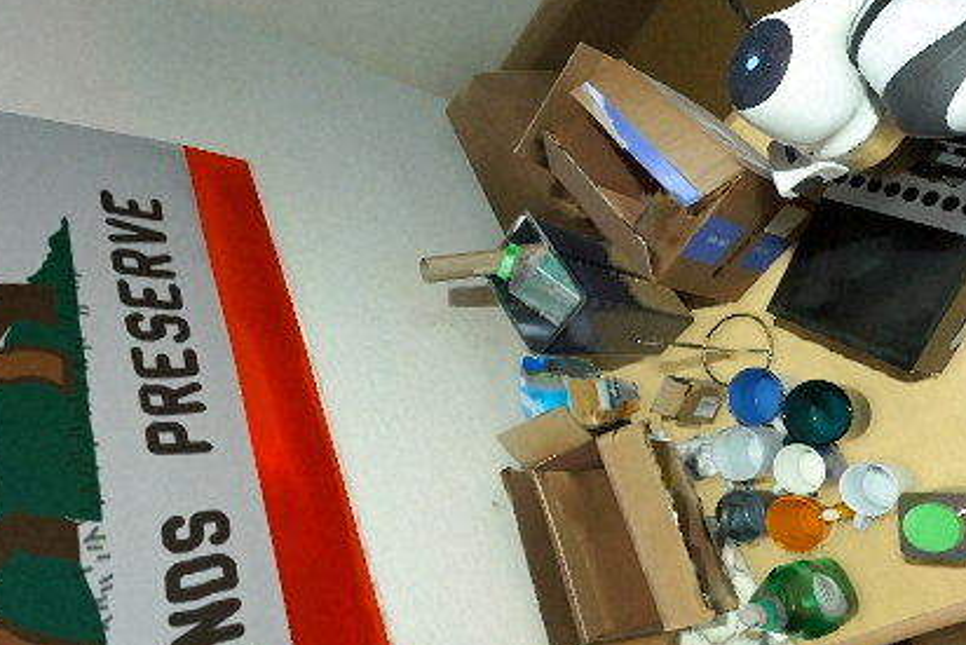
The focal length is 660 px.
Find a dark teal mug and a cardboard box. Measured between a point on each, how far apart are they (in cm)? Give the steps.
Dark teal mug: at (845, 411), depth ≈ 105.9 cm
Cardboard box: at (735, 226), depth ≈ 101.5 cm
Difference in the image plane ≈ 34.6 cm
Depth difference = 105.9 - 101.5 = 4.4 cm
Straight-line distance = √(difference in the image plane² + depth difference²) = √(34.6² + 4.4²) = 34.9 cm
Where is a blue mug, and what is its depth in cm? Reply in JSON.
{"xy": [749, 399], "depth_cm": 116.7}
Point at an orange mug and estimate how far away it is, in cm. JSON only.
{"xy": [805, 512], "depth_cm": 110.2}
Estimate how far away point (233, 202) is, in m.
1.181
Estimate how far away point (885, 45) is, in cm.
49.8
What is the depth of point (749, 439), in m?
1.171
